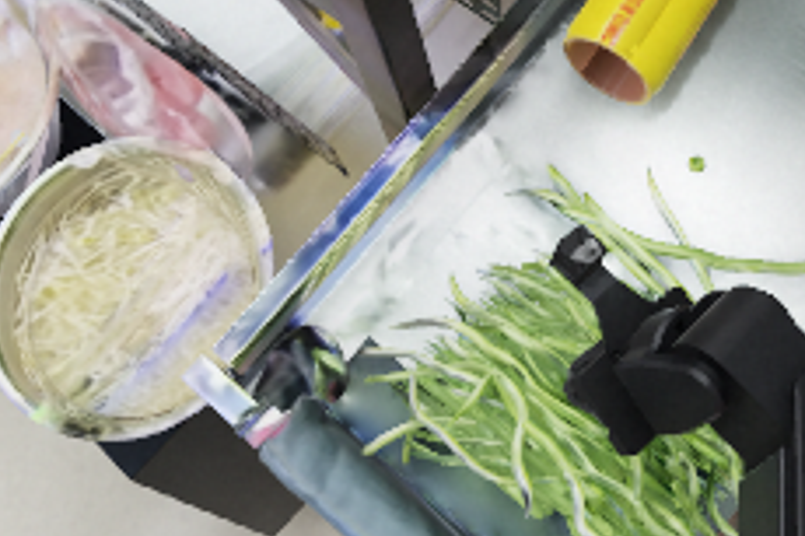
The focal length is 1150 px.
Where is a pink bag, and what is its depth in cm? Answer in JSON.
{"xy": [92, 50], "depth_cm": 127.8}
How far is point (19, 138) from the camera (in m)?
1.345
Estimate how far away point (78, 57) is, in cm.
128.9
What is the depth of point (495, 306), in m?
0.896
